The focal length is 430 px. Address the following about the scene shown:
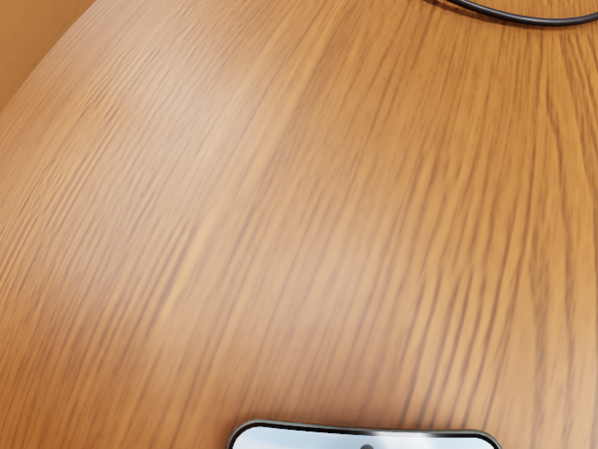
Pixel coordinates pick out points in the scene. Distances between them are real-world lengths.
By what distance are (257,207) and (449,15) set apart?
13.4 centimetres

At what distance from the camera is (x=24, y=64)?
19.9 cm

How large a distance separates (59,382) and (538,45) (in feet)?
0.796

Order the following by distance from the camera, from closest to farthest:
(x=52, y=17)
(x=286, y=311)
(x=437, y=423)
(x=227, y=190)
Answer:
(x=437, y=423)
(x=286, y=311)
(x=227, y=190)
(x=52, y=17)

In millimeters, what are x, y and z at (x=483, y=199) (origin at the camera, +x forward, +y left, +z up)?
(135, -62, 9)

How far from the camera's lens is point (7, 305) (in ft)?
0.460

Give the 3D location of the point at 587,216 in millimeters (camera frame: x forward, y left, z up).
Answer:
(128, -102, 5)

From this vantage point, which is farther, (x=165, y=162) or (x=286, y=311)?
(x=165, y=162)

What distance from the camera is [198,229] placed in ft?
0.469

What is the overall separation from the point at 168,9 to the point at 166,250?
14.7 centimetres

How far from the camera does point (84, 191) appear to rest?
0.519 ft

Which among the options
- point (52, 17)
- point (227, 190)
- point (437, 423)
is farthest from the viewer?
point (52, 17)

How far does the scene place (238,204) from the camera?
0.145 m

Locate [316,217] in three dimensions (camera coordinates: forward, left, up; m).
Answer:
(0.139, -0.006, 0.002)

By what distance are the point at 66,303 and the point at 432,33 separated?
0.187 m

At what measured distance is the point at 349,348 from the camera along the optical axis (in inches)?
4.69

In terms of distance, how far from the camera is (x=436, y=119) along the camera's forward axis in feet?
0.501

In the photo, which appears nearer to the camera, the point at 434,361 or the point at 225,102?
the point at 434,361

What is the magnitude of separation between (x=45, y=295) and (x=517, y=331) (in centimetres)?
16.3

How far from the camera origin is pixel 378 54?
172mm

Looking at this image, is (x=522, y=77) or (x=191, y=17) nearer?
(x=522, y=77)

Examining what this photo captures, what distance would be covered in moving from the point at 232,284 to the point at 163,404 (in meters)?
0.043

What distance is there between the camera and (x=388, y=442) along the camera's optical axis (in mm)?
98
